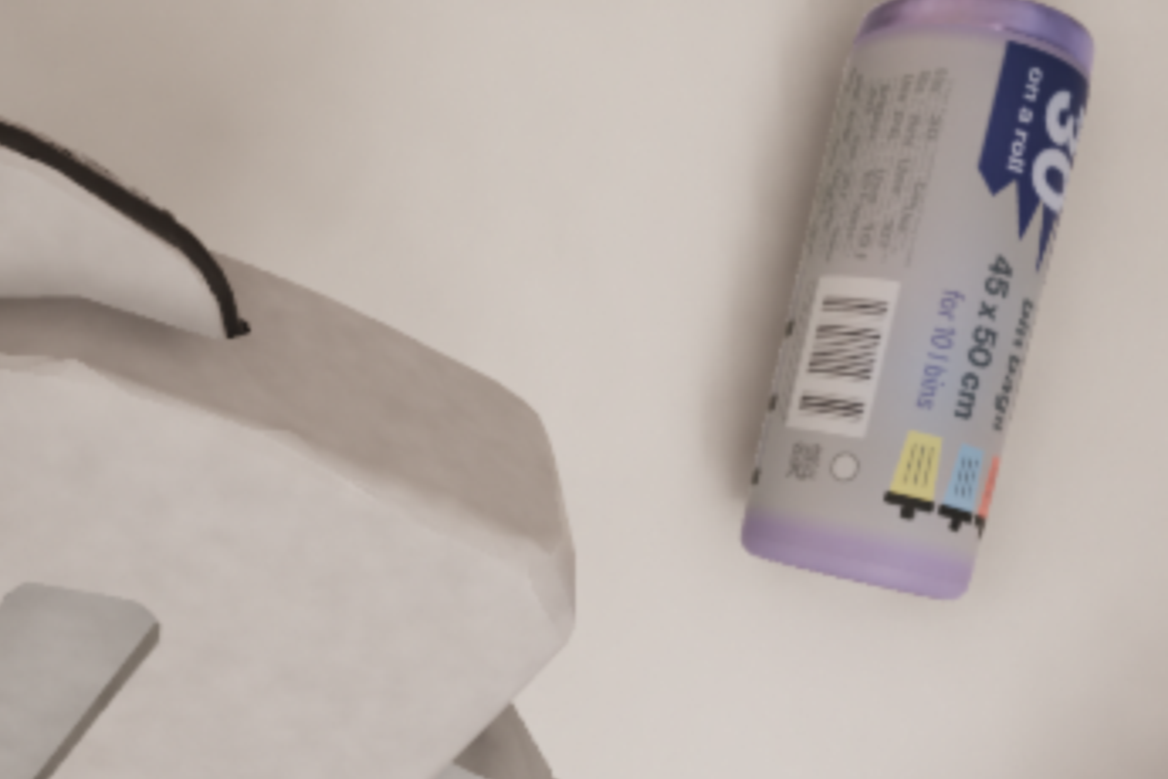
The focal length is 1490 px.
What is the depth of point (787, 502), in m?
0.285
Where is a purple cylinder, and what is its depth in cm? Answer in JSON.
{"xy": [895, 455], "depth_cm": 27.6}
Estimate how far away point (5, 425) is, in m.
0.141
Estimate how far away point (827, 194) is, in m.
0.290
